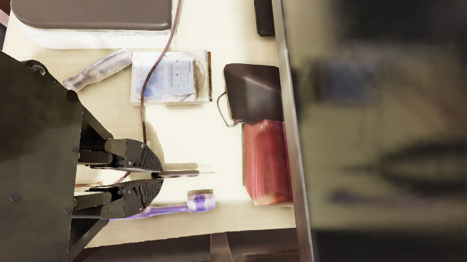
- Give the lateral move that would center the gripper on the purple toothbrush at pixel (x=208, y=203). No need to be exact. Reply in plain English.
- The sideways correction needed to align the end effector with the purple toothbrush at pixel (x=208, y=203) is 6 cm right.
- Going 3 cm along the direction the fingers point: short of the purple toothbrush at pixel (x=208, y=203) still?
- no
